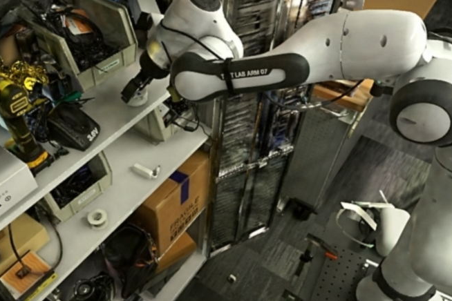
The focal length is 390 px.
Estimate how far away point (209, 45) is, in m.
0.73
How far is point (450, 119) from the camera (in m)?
0.55
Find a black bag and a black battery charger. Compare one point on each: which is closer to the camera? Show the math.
Black bag: pixel (139, 253), depth: about 130.8 cm
Black battery charger: pixel (74, 128), depth: about 88.2 cm
Compare the depths: 88.2 < 130.8
Closer: black battery charger
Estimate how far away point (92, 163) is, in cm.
115.5
